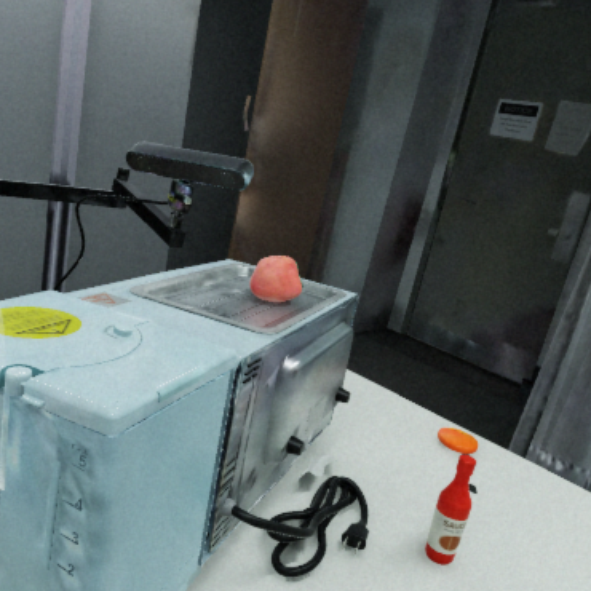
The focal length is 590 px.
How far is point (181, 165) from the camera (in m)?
0.754
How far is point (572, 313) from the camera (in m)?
1.882
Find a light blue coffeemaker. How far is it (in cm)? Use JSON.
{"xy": [32, 590], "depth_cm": 34.3}
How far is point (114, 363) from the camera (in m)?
0.361
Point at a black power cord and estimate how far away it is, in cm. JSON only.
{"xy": [317, 518], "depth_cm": 55.8}
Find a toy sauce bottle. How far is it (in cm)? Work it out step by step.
Location: (444, 535)
Edge pixels: (436, 563), (469, 455)
Span in the image = sqrt((469 - 436)**2 + (563 - 455)**2) = 113 px
True span ~ 11.2 cm
Distance from the camera = focal length * true span / span in the image = 590 * 11.2 / 113 = 58.5 cm
